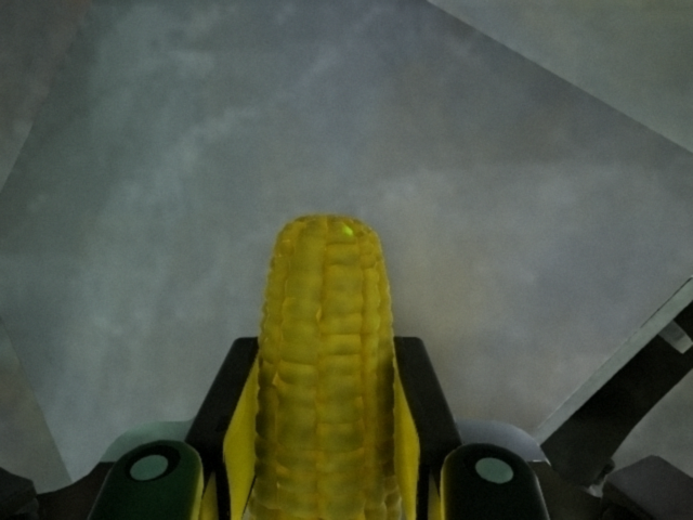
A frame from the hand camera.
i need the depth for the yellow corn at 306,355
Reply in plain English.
Seen from the camera, the yellow corn at 306,355 lies at a depth of 0.087 meters.
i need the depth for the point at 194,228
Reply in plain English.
Seen from the camera, the point at 194,228 lies at a depth of 0.186 meters.
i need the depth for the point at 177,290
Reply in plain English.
Seen from the camera, the point at 177,290 lies at a depth of 0.187 meters.
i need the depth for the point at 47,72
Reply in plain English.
Seen from the camera, the point at 47,72 lies at a depth of 0.250 meters.
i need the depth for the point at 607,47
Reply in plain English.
Seen from the camera, the point at 607,47 lies at a depth of 0.087 meters.
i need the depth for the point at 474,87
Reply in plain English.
Seen from the camera, the point at 474,87 lies at a depth of 0.132 meters.
